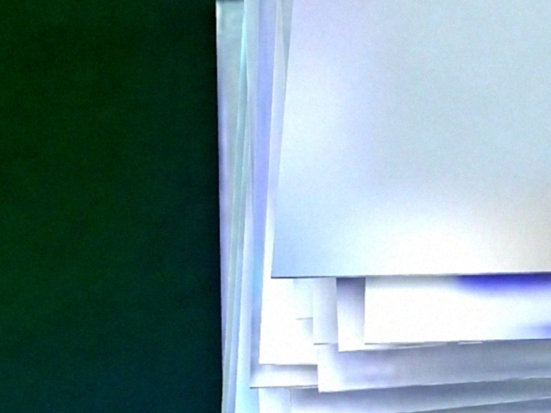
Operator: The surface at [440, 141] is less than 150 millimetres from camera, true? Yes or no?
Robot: no
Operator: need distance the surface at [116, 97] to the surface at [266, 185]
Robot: 139 millimetres
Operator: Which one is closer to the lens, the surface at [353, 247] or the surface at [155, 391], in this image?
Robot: the surface at [353, 247]
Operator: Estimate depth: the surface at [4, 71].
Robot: 411 millimetres
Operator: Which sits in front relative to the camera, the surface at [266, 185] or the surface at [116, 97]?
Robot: the surface at [266, 185]
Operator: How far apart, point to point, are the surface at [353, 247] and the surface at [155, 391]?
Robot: 151 millimetres
